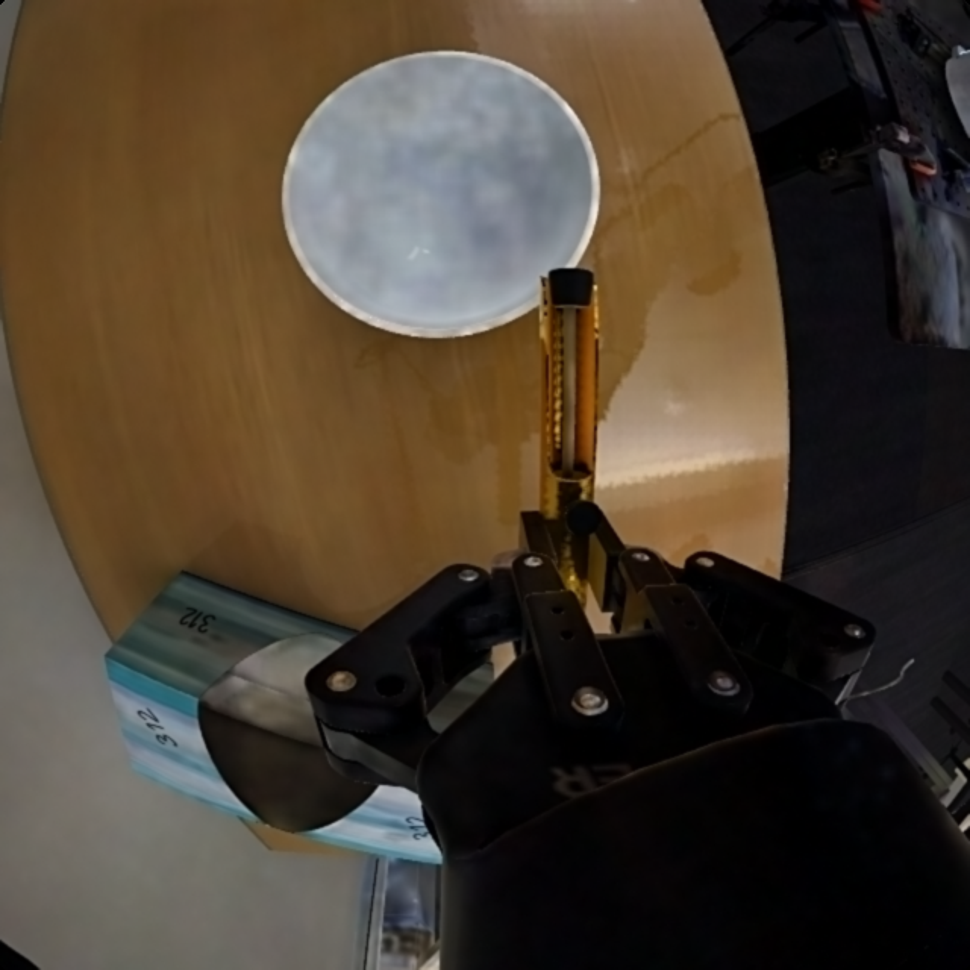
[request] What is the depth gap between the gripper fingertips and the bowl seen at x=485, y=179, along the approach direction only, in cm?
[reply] 8.4cm
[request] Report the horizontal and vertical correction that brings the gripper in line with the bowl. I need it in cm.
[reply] left 2.5cm; up 15.3cm
